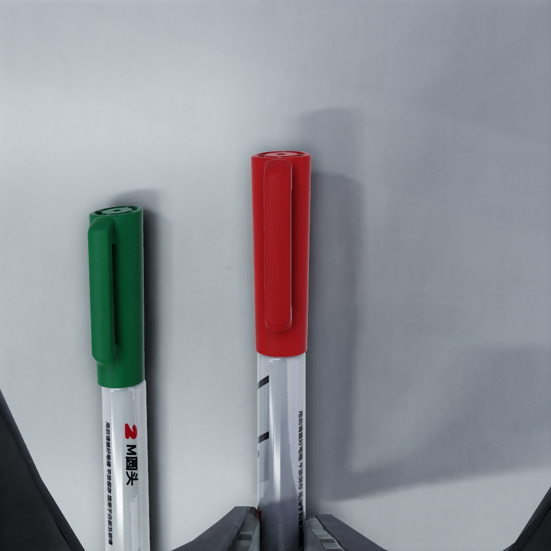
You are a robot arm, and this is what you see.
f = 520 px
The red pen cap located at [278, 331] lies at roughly 102 millimetres from the camera.
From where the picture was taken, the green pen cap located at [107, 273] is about 113 millimetres away.
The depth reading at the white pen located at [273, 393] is 106 millimetres.
